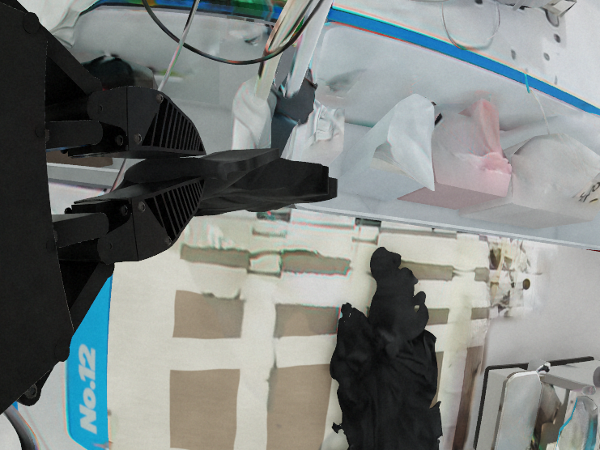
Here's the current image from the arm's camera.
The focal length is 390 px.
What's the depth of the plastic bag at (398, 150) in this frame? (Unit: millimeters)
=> Approx. 689 millimeters.
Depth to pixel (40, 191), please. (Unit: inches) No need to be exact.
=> Approx. 3 inches.
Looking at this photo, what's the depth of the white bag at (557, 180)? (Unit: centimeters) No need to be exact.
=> Approx. 77 centimeters.
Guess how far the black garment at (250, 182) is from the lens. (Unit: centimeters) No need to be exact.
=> Approx. 28 centimeters.
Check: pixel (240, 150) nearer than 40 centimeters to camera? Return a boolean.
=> True
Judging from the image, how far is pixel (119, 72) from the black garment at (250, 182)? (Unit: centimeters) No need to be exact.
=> Approx. 63 centimeters.
